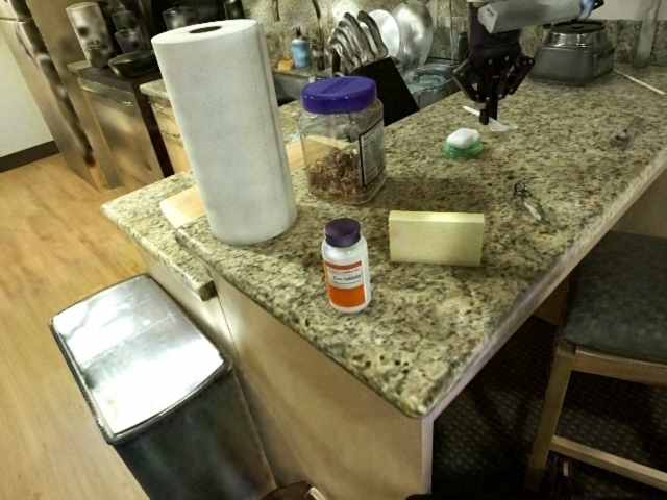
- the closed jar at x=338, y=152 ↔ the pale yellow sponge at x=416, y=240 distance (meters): 0.201
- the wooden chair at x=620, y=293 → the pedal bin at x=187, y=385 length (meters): 0.912
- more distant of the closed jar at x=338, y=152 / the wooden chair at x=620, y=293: wooden chair
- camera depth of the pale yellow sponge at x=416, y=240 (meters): 0.560
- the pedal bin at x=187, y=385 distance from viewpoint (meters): 0.847
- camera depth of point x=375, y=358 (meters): 0.461
